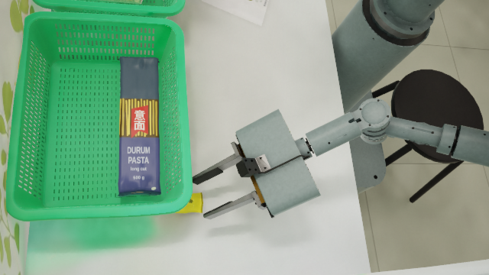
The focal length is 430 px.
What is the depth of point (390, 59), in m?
0.923
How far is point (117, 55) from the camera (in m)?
0.816
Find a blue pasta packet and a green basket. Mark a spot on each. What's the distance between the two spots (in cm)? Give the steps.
Blue pasta packet: pixel (132, 158), depth ≈ 73.4 cm
Green basket: pixel (121, 206), depth ≈ 64.0 cm
Gap in the image plane ≈ 6.7 cm
Depth gap = 73.4 − 64.0 = 9.4 cm
Straight-line distance = √(gap in the image plane² + depth gap²) = √(6.7² + 9.4²) = 11.5 cm
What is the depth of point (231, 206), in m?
0.693
